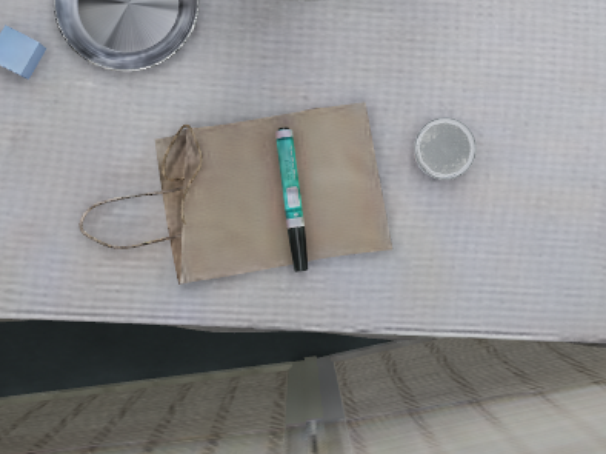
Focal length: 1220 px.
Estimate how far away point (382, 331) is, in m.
1.193
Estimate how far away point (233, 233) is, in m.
1.174
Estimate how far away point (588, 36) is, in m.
1.259
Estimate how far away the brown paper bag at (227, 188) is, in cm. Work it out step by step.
True size ≈ 14.5 cm
Opposite edges: (217, 124), (241, 273)
Size in pixels = √((241 - 217)² + (273 - 124)²) = 151 px
Depth = focal length × true size / size in pixels = 1220 × 14.5 / 151 = 117.2 cm
